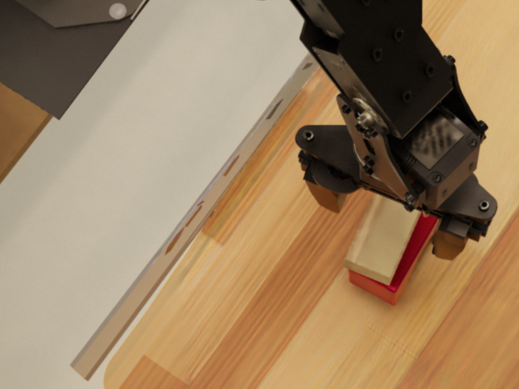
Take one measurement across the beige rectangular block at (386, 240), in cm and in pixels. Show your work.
True size ≈ 2.6 cm
Edge pixels: (358, 228), (404, 249)
Apparent size = √((404 - 358)² + (249 - 228)²) = 51 px
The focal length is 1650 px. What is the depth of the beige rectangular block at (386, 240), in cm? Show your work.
Depth = focal length × true size / apparent size = 1650 × 2.6 / 51 = 84.1 cm
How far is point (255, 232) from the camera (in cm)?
89.8
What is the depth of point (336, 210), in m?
0.832
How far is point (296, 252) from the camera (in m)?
0.894
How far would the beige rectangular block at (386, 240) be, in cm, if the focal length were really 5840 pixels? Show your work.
Depth = focal length × true size / apparent size = 5840 × 2.6 / 51 = 297.7 cm
